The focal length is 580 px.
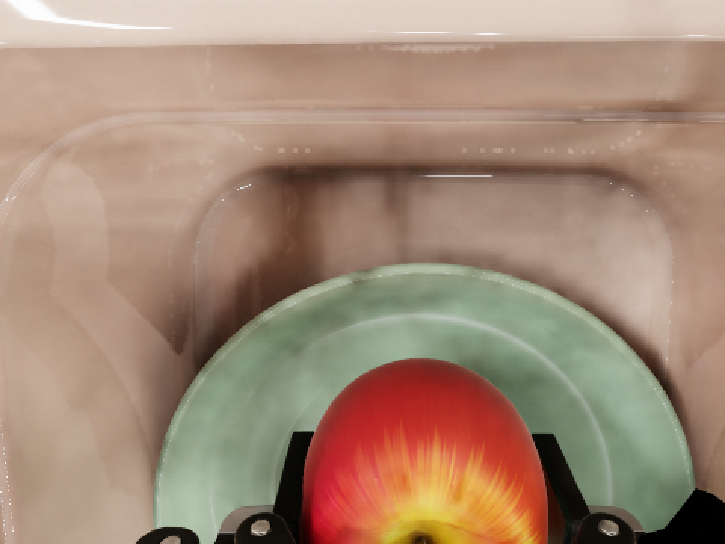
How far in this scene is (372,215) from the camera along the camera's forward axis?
0.219 m

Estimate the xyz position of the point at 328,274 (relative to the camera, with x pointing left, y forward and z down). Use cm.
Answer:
(1.3, 22.5, 0.1)

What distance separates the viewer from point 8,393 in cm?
14.0

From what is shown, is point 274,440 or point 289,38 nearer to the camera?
point 289,38

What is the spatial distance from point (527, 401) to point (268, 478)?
4.22 inches

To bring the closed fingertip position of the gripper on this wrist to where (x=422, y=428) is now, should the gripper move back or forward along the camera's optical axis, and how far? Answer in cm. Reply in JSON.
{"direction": "back", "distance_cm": 4.8}

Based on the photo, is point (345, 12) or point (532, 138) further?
point (532, 138)

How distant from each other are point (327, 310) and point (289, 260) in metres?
0.031

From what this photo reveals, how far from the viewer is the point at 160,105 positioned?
11.6 cm

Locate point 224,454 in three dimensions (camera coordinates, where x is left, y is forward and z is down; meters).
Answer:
(0.054, 0.226, 0.071)

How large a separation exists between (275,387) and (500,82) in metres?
0.160

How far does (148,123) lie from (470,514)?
0.109 metres

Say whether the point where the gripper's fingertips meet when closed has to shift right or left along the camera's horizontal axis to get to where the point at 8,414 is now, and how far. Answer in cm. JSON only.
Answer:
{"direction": "left", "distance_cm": 10.2}

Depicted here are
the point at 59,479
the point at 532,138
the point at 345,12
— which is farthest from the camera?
the point at 59,479

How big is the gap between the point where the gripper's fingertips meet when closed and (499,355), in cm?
5.5

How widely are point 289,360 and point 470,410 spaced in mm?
96

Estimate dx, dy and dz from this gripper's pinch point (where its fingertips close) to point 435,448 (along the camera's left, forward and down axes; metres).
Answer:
(0.001, -0.052, -0.016)

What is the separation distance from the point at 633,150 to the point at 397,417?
9.6 centimetres

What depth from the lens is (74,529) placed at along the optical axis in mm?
167

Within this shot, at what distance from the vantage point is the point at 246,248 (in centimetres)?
22.7

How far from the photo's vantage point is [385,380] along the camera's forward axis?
0.506 ft

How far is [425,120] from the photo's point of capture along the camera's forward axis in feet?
0.384

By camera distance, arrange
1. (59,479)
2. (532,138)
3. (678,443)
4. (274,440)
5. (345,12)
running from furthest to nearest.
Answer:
1. (274,440)
2. (678,443)
3. (59,479)
4. (532,138)
5. (345,12)

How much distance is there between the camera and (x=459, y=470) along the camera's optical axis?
0.415 feet

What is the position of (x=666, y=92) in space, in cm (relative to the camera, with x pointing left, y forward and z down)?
(-5.3, 9.7, -3.1)

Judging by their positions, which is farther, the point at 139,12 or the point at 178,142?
the point at 178,142

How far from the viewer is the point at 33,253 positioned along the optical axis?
0.143 metres
